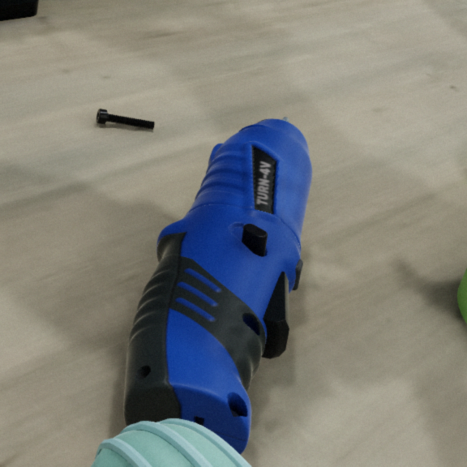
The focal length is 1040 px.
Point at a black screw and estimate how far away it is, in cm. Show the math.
Position in the image: (102, 114)
Edge pixels: (96, 115), (154, 125)
Size in the image = sqrt((154 - 96)^2 + (125 - 115)^2) = 59 px
Real size: about 3.0 cm
Depth = focal length * real size / size in the image = 1040 * 3.0 / 59 = 52.9 cm
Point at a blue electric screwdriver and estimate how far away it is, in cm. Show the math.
Position in the image: (194, 312)
Edge pixels: (157, 259), (290, 292)
Size in the image = sqrt((290 - 157)^2 + (292 - 259)^2) = 137 px
Real size: about 5.2 cm
Depth = focal length * real size / size in the image = 1040 * 5.2 / 137 = 39.5 cm
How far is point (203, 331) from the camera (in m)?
0.35
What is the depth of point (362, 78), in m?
0.67
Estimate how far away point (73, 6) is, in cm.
63.7
